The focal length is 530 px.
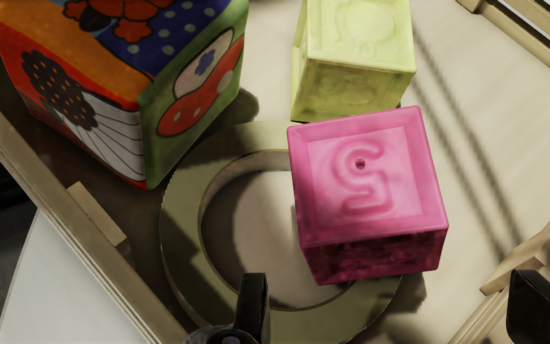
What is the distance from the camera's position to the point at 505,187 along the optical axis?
0.958 ft

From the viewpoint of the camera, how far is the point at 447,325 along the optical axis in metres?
0.250

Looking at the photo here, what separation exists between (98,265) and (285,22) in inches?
7.70

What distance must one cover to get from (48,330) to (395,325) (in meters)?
0.153

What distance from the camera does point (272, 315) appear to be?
22.3 cm

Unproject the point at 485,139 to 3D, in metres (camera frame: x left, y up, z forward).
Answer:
(-0.121, 0.019, 0.306)

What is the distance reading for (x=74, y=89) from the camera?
0.206 metres

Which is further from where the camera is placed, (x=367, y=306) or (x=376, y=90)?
(x=376, y=90)

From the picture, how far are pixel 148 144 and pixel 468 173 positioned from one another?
6.84 inches

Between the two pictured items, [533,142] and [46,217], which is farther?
[533,142]

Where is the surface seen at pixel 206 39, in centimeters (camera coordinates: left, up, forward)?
(2.7, 5.3, 21.5)

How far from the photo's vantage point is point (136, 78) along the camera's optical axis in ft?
0.642

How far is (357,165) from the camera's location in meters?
0.207

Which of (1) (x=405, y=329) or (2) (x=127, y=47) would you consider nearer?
(2) (x=127, y=47)

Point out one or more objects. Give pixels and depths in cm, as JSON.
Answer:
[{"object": "pink block", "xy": [377, 215], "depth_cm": 19.5}]

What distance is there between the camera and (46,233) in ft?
0.815

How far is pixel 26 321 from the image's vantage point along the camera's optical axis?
0.229 m

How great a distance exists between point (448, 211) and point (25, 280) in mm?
208
